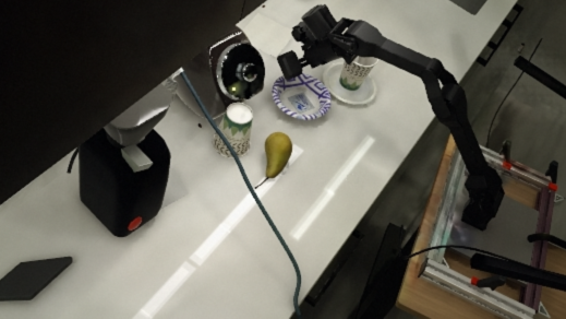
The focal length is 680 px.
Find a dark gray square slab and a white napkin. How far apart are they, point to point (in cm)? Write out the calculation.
Dark gray square slab: at (15, 287), depth ~ 122.2 cm
White napkin: at (271, 32), depth ~ 185.7 cm
Gap in the image plane ~ 67.5 cm
Depth gap = 185.7 - 122.2 = 63.5 cm
Distance = sqrt(gap in the image plane**2 + depth gap**2) = sqrt(67.5**2 + 63.5**2) = 92.7 cm
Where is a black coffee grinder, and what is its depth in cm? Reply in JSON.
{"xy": [109, 184], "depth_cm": 124.1}
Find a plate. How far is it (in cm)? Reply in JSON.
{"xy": [315, 97], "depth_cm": 174.5}
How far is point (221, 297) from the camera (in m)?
1.341
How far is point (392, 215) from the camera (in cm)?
267.2
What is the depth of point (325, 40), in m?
1.573
